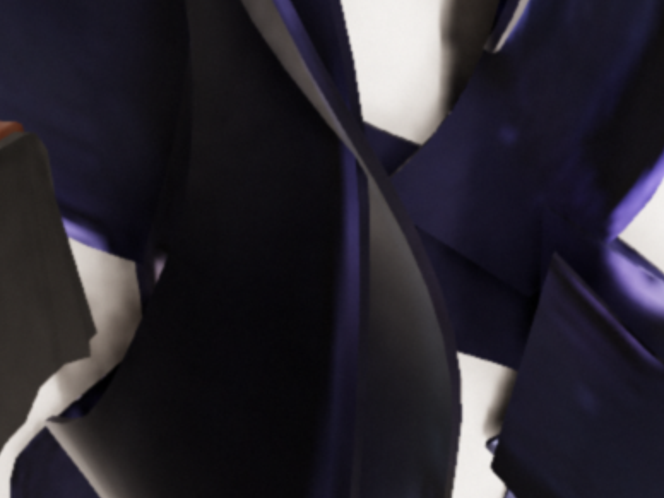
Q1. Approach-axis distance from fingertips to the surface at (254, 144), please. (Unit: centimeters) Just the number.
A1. 2.2

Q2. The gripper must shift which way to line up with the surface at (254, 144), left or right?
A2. left

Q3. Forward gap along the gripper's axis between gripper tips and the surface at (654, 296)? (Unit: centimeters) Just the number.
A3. 3.3

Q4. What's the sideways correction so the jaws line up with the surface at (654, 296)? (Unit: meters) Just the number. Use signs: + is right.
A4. +0.044

